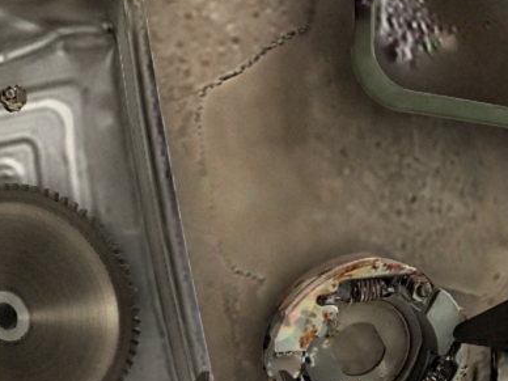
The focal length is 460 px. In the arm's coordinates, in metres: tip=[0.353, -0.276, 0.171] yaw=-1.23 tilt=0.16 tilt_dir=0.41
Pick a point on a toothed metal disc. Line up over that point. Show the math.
Toothed metal disc: at (60, 261)
Spot straight below the gripper: (237, 296)
Offset right in the image ~ -0.081 m
Offset up in the image ~ 0.017 m
Image right, in the arm's axes = (cos(yaw), sin(yaw)) = (cos(-1.23), sin(-1.23)) = (0.334, -0.942)
Image up, in the arm's axes = (-sin(yaw), cos(yaw)) = (0.942, 0.334)
Move = offset right * image right + offset up * image up = -0.081 * (0.334, -0.942) + 0.017 * (0.942, 0.334) = (-0.011, 0.082) m
Goal = tip + move = (0.353, -0.276) + (-0.011, 0.082) = (0.342, -0.194) m
Distance to move = sqrt((-0.011)**2 + 0.082**2) = 0.083 m
Lined up before moving (within 0.02 m)? 0.083 >= 0.02, so no
